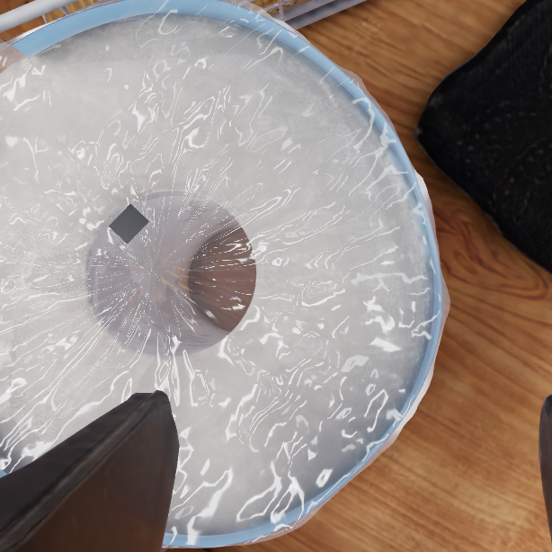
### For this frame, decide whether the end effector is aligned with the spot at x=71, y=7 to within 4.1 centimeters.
No.

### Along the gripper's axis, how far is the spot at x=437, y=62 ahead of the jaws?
16.3 centimeters.

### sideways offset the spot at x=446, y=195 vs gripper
2.7 centimeters to the right.

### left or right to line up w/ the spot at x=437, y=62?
Right.

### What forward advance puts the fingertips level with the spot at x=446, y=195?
13.1 centimeters.

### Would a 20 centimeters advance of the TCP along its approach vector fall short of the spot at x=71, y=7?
No.

